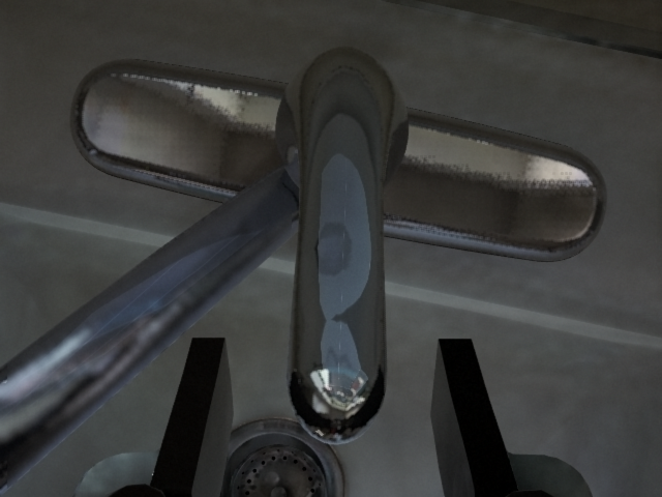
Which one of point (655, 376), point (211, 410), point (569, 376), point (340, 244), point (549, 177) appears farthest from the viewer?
point (569, 376)

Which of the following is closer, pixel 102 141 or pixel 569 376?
pixel 102 141

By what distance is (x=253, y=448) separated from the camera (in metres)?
0.55

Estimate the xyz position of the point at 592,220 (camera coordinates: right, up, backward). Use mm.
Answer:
(120, 13, -293)

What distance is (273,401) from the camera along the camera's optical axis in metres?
0.51

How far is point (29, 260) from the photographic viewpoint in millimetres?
484

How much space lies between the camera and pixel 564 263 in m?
0.31

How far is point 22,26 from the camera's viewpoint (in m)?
0.31

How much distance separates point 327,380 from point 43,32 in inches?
10.43

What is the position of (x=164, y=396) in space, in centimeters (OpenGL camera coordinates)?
(-13.1, -11.7, -50.3)

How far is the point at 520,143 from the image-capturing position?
0.29m

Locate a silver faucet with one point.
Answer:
(500, 168)

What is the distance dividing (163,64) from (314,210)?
7.33 inches

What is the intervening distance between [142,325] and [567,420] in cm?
40.1

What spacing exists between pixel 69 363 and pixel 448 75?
21.0 centimetres

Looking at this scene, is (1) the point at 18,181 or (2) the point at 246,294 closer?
(1) the point at 18,181

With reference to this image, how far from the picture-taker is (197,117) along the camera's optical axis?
11.43 inches

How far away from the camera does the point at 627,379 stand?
473 millimetres
